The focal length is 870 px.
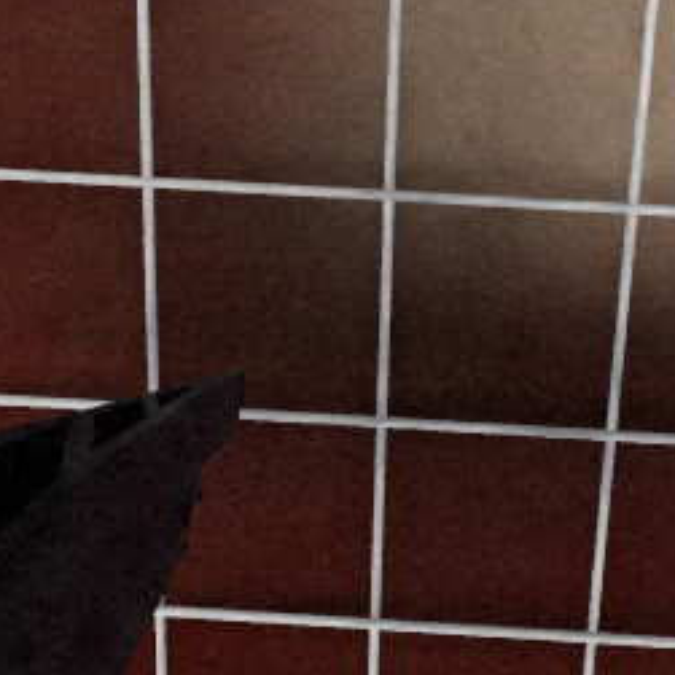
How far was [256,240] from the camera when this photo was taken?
0.18 meters

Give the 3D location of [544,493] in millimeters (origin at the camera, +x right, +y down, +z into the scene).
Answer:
(46, 34, 196)

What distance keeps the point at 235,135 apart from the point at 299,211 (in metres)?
0.02

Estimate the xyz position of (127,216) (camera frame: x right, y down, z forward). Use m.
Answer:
(-0.043, -0.026, 0.188)

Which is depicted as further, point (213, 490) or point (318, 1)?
point (213, 490)

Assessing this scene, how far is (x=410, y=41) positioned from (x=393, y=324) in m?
0.06

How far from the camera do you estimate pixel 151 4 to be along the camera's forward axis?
0.562ft

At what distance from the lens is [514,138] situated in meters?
0.17

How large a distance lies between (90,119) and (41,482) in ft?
0.36

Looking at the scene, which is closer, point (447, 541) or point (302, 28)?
point (302, 28)

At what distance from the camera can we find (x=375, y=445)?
19.8 cm

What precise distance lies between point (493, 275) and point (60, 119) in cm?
9.5

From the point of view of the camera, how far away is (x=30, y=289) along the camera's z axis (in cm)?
19.8

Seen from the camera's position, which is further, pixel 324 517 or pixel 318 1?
pixel 324 517

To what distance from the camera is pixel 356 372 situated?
193mm

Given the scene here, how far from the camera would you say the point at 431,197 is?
0.17 metres

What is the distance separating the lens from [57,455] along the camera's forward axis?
91 mm

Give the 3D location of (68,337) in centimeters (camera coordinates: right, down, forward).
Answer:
(-5.7, -0.1, 20.0)

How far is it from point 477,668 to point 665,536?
0.06 meters

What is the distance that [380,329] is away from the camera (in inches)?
7.32
